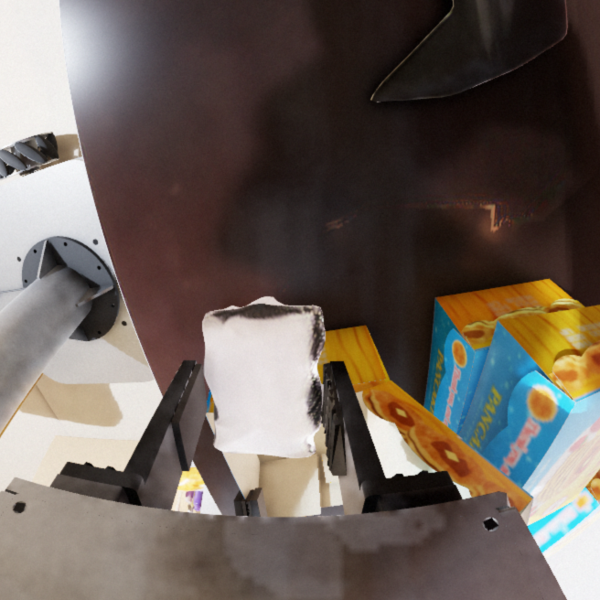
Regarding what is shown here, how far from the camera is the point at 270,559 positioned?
6.5cm

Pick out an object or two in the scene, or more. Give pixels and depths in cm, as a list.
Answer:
- white pack [252, 405]: 17.2 cm

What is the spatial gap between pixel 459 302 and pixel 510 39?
0.189 metres

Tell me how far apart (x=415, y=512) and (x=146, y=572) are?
6.5 centimetres

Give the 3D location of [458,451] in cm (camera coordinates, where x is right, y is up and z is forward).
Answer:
(8.1, -7.7, 16.0)

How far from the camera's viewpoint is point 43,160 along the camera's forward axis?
67.0 centimetres

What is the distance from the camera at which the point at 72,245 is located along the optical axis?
59.8 centimetres

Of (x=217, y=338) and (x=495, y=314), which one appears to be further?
(x=495, y=314)

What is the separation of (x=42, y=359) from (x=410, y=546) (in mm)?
607

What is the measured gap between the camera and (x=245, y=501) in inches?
10.60

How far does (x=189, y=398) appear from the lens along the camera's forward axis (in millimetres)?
139

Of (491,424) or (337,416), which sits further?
(491,424)

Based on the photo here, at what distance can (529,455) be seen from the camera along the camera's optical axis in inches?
6.07

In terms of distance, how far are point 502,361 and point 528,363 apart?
0.025 meters

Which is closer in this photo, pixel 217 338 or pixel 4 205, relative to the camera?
pixel 217 338

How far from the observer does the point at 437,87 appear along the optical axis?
17.6cm

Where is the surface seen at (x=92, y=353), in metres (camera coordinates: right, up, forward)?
(-0.482, -0.128, 0.739)

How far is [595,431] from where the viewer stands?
5.92 inches
